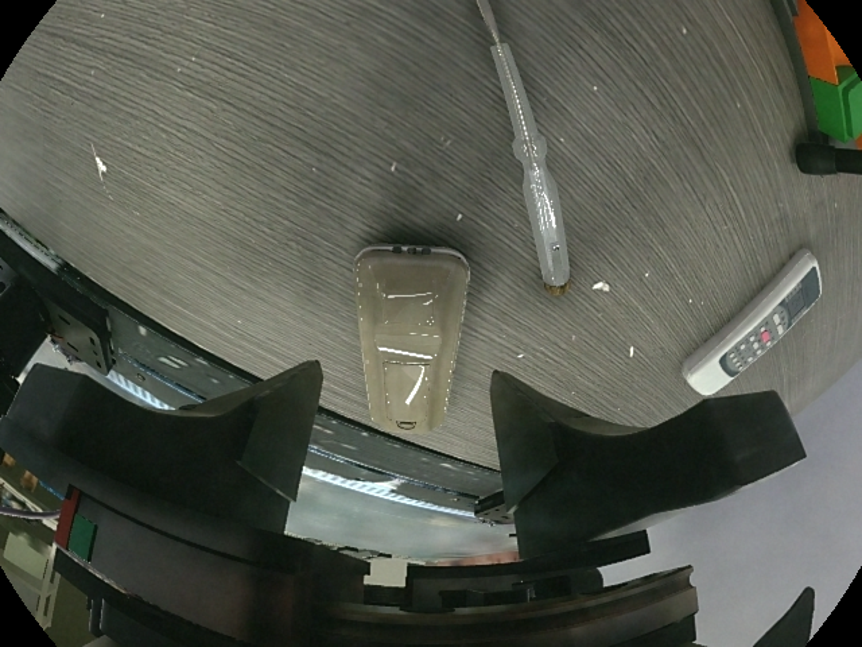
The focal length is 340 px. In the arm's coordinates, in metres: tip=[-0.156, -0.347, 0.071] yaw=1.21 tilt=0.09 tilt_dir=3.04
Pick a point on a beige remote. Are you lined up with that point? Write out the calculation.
Beige remote: pixel (395, 305)
Going straight down, the gripper lands at: (408, 327)
Error right in the picture ≈ -0.006 m
Error up in the picture ≈ 0.015 m
Picture right, in the arm's axes = (cos(yaw), sin(yaw)) = (cos(1.21), sin(1.21)) = (0.353, 0.936)
Picture up, in the arm's axes = (-sin(yaw), cos(yaw)) = (-0.936, 0.353)
Move = error right × picture right + error up × picture up = -0.006 × (0.353, 0.936) + 0.015 × (-0.936, 0.353) = (-0.016, 0.000) m
Goal = tip + move = (-0.156, -0.347) + (-0.016, 0.000) = (-0.172, -0.347) m
Length of the move = √((-0.016)² + 0.000²) = 0.016 m
Lined up (within 0.02 m)? 0.016 < 0.02, so yes
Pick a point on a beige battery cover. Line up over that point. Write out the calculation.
Beige battery cover: pixel (411, 380)
Going straight down, the gripper lands at: (408, 327)
Error right in the picture ≈ 0.002 m
Error up in the picture ≈ -0.033 m
Picture right, in the arm's axes = (cos(yaw), sin(yaw)) = (cos(1.21), sin(1.21)) = (0.353, 0.936)
Picture up, in the arm's axes = (-sin(yaw), cos(yaw)) = (-0.936, 0.353)
Move = error right × picture right + error up × picture up = 0.002 × (0.353, 0.936) + (-0.033) × (-0.936, 0.353) = (0.032, -0.010) m
Goal = tip + move = (-0.156, -0.347) + (0.032, -0.010) = (-0.124, -0.357) m
Length of the move = √(0.032² + (-0.010)²) = 0.034 m
Lined up already (within 0.02 m)? 0.034 ≥ 0.02, so no
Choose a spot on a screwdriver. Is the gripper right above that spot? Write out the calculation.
Screwdriver: pixel (548, 239)
Going straight down, the gripper lands at: (408, 327)
Error right in the picture ≈ 0.056 m
Error up in the picture ≈ 0.046 m
Picture right, in the arm's axes = (cos(yaw), sin(yaw)) = (cos(1.21), sin(1.21)) = (0.353, 0.936)
Picture up, in the arm's axes = (-sin(yaw), cos(yaw)) = (-0.936, 0.353)
Move = error right × picture right + error up × picture up = 0.056 × (0.353, 0.936) + 0.046 × (-0.936, 0.353) = (-0.023, 0.069) m
Goal = tip + move = (-0.156, -0.347) + (-0.023, 0.069) = (-0.179, -0.278) m
Length of the move = √((-0.023)² + 0.069²) = 0.073 m
Lined up (within 0.02 m)? 0.073 ≥ 0.02, so no
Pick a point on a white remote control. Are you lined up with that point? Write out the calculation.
White remote control: pixel (749, 329)
Going straight down, the gripper lands at: (408, 327)
Error right in the picture ≈ 0.219 m
Error up in the picture ≈ 0.009 m
Picture right, in the arm's axes = (cos(yaw), sin(yaw)) = (cos(1.21), sin(1.21)) = (0.353, 0.936)
Picture up, in the arm's axes = (-sin(yaw), cos(yaw)) = (-0.936, 0.353)
Move = error right × picture right + error up × picture up = 0.219 × (0.353, 0.936) + 0.009 × (-0.936, 0.353) = (0.069, 0.208) m
Goal = tip + move = (-0.156, -0.347) + (0.069, 0.208) = (-0.087, -0.139) m
Length of the move = √(0.069² + 0.208²) = 0.219 m
Lined up (within 0.02 m)? 0.219 ≥ 0.02, so no
